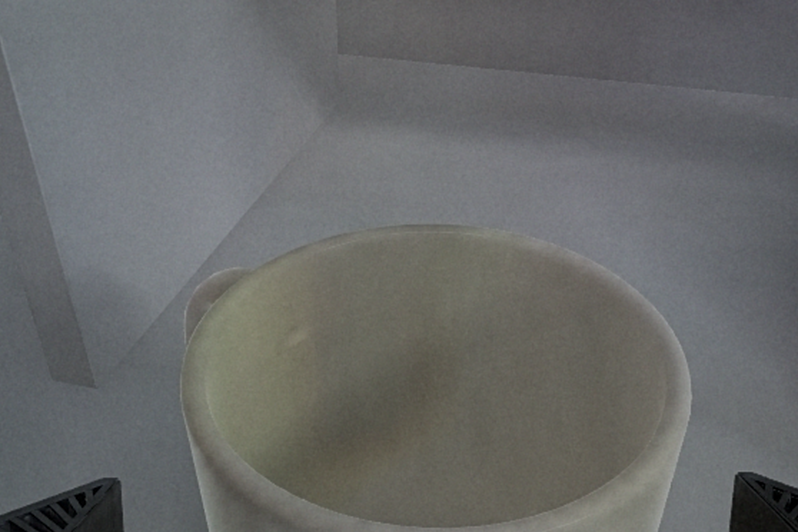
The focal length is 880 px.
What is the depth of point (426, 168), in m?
0.409
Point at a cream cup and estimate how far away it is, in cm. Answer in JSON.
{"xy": [454, 521], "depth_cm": 22.4}
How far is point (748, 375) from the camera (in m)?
0.290
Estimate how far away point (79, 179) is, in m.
0.256
